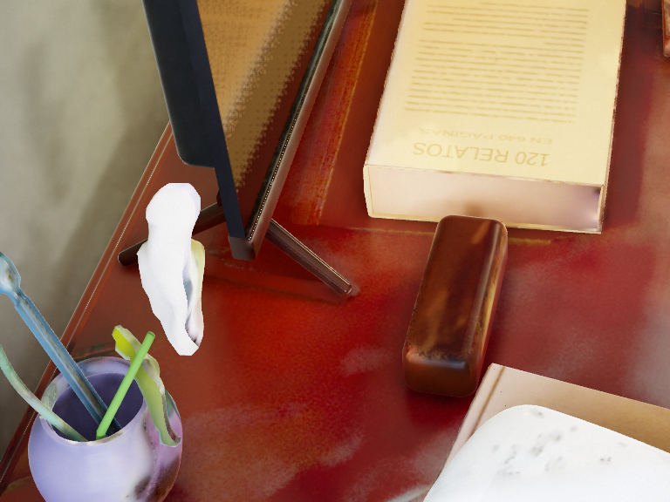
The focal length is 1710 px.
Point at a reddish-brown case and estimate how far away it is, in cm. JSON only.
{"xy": [467, 265], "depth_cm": 105.6}
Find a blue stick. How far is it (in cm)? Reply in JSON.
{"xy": [8, 273], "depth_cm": 94.5}
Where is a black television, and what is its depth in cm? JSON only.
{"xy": [220, 81], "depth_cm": 96.4}
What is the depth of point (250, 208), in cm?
104.9
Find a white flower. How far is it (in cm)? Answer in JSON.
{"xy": [175, 214], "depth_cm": 82.9}
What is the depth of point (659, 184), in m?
1.142
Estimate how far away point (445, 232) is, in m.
1.076
